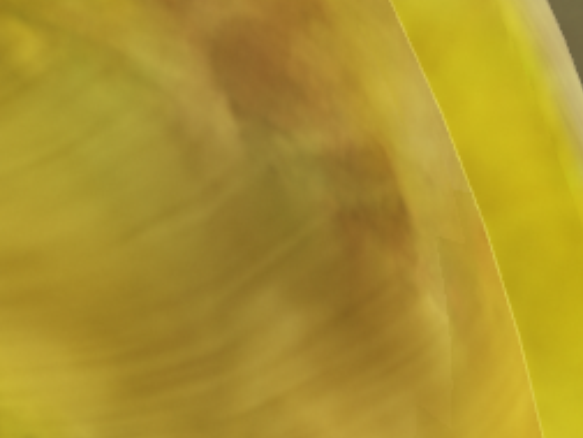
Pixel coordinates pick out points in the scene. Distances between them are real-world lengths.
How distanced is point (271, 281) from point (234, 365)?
18 millimetres

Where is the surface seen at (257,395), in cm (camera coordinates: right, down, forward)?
(-0.5, 2.8, 26.4)

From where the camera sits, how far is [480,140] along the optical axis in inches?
4.65

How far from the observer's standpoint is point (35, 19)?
268mm

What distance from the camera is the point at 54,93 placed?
0.271 metres

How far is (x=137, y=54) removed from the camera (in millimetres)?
261

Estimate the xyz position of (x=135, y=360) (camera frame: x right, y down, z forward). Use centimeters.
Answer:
(-2.6, 2.4, 27.8)

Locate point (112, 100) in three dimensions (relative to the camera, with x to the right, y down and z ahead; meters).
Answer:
(-0.029, -0.019, 0.267)

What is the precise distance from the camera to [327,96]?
230 mm

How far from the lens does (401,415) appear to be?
0.765 feet

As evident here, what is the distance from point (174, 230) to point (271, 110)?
3.4cm

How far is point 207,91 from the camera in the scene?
0.254 metres

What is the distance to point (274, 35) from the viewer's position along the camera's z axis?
0.769ft

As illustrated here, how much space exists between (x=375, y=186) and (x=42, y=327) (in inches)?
3.20

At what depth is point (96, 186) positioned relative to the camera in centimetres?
27.3
